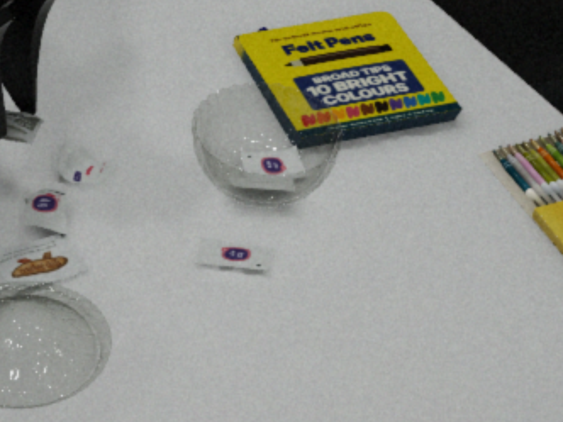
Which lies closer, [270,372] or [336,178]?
[270,372]

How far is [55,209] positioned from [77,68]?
20.6cm

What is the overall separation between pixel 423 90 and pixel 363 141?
0.082 metres

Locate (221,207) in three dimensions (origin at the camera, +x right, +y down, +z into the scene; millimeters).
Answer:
(-50, -3, 1198)

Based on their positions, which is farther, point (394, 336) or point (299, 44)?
point (299, 44)

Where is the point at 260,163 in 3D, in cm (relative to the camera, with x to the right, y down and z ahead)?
(-1.8, -4.1, 123.4)

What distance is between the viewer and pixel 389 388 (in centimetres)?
106.5

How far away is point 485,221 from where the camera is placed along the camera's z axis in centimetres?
121.8

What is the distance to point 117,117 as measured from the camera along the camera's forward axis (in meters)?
1.274

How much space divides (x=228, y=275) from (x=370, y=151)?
0.208 meters

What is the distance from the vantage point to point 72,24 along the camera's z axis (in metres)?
1.372

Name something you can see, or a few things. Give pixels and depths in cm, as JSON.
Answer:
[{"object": "clear bowl", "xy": [217, 144], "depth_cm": 123.6}, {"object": "small packet", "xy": [233, 255], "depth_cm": 115.3}, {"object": "clear round container", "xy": [68, 346], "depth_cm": 103.5}]

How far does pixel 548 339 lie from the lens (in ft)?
3.672

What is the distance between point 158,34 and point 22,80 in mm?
270

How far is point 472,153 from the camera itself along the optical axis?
4.218 ft

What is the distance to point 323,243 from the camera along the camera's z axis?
46.36 inches

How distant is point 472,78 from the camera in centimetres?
137.2

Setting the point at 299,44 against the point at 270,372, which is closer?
the point at 270,372
